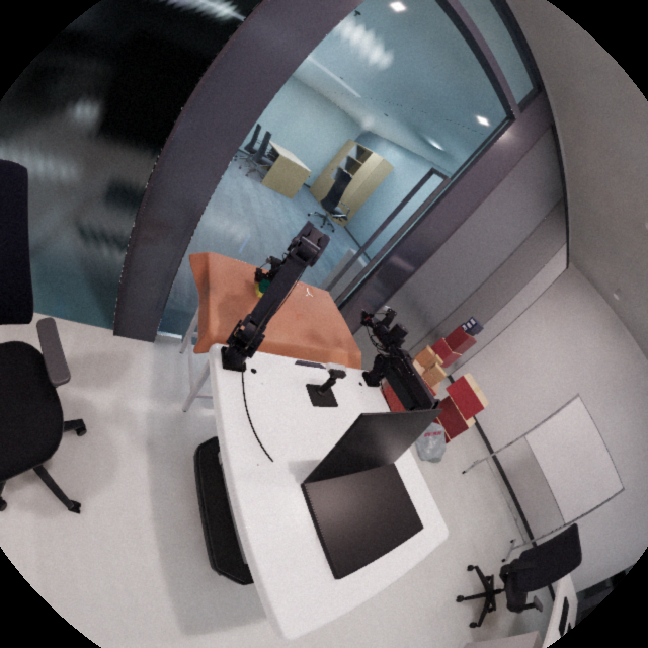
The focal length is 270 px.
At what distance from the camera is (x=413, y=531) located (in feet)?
2.007

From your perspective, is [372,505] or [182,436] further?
[182,436]

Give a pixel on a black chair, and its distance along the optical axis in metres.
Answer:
(27, 367), 0.469 metres

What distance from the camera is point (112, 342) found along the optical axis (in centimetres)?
116.8

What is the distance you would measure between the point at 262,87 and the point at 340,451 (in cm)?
109.9

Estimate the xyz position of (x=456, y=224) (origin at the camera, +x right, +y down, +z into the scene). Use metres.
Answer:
(0.811, -0.612, 1.452)

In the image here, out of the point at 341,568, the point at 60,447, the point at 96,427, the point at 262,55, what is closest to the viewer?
the point at 341,568

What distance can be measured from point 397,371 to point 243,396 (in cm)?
62.4

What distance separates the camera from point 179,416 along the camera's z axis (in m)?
1.190

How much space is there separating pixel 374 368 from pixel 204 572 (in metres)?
1.168

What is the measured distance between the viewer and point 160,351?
1356 millimetres

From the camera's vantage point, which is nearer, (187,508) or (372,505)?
(372,505)

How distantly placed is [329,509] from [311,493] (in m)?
0.063

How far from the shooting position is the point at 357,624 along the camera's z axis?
31.32 inches

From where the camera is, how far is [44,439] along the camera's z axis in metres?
0.412

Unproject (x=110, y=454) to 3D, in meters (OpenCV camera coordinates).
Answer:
(-0.929, 0.567, 0.827)

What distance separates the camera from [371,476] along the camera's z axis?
69.8 centimetres

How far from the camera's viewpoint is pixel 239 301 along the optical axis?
1.000m

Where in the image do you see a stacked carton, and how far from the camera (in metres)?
[459,341], 2.347 metres
